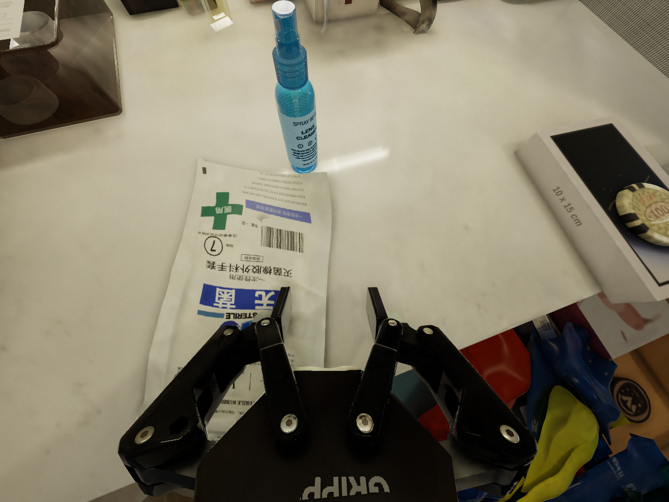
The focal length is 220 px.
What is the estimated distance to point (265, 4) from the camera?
1.032 ft

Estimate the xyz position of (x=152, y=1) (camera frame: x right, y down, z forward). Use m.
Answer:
(-0.258, -0.351, 0.289)

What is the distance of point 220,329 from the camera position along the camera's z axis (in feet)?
0.389

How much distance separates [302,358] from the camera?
17.0cm

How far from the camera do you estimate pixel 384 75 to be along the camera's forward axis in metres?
0.281

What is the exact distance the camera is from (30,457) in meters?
0.149

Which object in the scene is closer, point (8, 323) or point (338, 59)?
point (8, 323)

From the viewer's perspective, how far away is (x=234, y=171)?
0.220m

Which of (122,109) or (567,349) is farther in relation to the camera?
(567,349)

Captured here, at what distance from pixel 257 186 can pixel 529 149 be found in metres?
0.292

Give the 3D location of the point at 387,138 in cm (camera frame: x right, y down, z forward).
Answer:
(5.9, -13.2, 25.0)

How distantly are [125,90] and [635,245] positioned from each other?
1.804ft

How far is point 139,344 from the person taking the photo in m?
0.173

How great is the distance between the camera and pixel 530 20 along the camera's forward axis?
33.2 cm

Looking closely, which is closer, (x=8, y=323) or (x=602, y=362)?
(x=8, y=323)

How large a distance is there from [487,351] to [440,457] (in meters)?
0.295

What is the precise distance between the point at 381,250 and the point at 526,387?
0.277 meters
